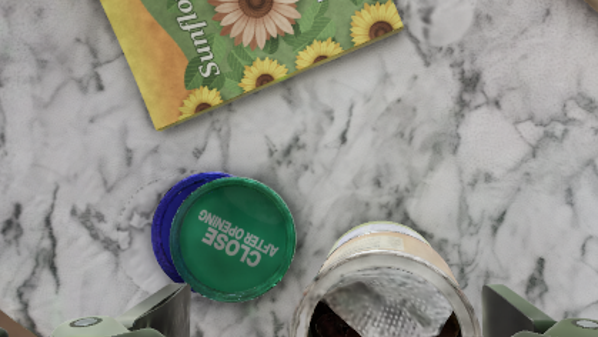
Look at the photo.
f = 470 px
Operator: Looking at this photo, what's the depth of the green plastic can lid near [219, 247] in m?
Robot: 0.334 m
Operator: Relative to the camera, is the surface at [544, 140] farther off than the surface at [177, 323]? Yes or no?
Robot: Yes
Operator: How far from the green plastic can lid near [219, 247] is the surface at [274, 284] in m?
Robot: 0.046 m
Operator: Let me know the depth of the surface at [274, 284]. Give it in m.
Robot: 0.329 m
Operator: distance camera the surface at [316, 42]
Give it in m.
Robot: 0.325 m
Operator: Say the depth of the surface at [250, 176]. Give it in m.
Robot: 0.344 m
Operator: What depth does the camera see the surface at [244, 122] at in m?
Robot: 0.344 m
